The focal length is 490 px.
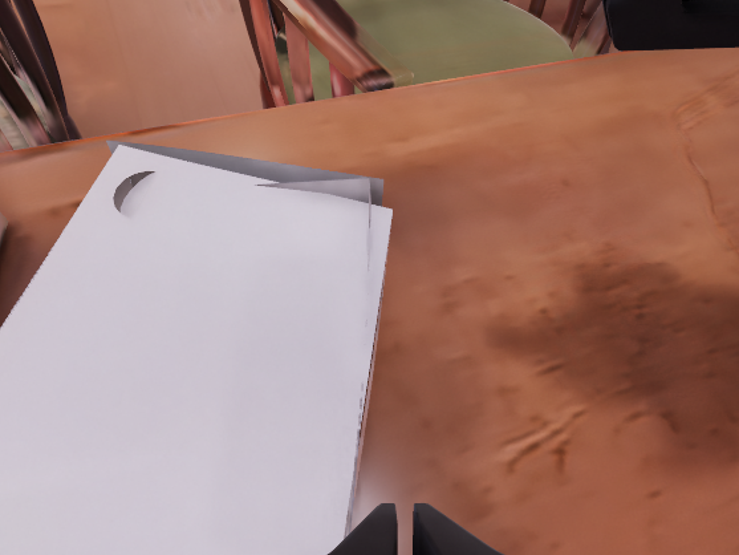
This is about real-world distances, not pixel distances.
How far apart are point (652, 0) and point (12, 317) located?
0.656 feet

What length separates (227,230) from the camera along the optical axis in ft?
0.622

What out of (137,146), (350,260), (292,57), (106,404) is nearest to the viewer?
(106,404)

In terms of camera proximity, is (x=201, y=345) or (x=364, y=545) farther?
(x=201, y=345)

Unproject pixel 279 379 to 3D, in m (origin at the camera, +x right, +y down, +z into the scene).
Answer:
(-0.029, 0.033, 0.157)

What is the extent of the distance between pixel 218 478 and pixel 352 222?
0.108 meters

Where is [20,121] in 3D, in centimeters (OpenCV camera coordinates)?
(-38.8, -17.4, 56.2)

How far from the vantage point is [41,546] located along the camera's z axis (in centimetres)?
12.5

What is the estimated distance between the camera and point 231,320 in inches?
6.58

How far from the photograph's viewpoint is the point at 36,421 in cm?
14.2

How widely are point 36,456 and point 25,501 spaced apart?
1.2cm

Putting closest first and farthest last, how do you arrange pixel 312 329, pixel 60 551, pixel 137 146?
pixel 60 551
pixel 312 329
pixel 137 146

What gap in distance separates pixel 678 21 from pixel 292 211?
139mm

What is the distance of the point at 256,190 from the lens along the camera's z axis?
0.669 ft

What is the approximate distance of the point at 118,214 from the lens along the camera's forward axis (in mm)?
186

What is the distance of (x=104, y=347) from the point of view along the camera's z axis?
157mm

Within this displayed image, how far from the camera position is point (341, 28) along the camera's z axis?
1.691 feet

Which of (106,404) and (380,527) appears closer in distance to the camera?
(380,527)

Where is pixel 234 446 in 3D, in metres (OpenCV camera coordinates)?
(-0.040, 0.050, 0.144)

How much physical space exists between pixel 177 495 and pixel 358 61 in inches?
18.10

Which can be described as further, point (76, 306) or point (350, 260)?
point (350, 260)

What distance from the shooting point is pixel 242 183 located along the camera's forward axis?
20.5 cm

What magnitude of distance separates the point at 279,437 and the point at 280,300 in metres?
0.049
